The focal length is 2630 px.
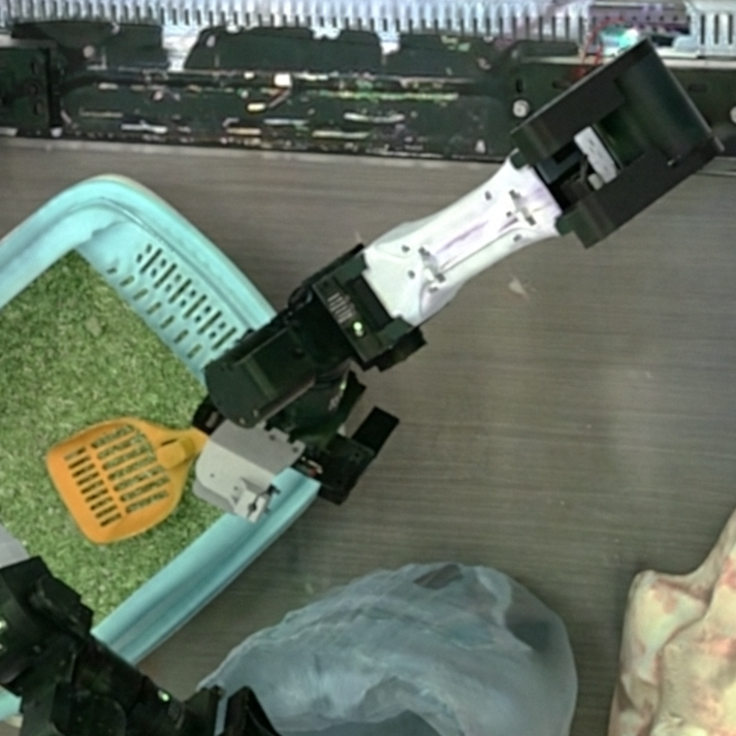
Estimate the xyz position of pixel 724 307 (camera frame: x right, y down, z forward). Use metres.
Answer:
(0.290, -0.050, 2.140)

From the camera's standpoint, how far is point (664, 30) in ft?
6.872

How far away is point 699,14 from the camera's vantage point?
208.3 centimetres

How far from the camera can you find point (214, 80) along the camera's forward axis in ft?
7.302

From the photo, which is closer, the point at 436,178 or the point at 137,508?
the point at 436,178

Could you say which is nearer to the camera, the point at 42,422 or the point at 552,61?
the point at 552,61

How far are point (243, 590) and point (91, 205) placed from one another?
1.302 feet

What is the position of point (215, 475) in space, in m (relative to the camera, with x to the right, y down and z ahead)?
(-0.113, 0.079, 1.939)

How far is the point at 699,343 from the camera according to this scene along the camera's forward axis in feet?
7.071

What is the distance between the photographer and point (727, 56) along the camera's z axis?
6.920 ft

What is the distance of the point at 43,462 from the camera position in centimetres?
236.4

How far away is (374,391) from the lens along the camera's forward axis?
7.416ft

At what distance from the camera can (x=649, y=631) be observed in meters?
2.194

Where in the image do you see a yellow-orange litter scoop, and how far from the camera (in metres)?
(89, 523), 2.338 metres

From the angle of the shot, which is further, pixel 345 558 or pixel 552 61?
pixel 345 558

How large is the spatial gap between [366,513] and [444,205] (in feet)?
0.946

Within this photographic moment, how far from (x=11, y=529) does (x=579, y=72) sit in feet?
2.277

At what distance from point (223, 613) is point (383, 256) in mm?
650
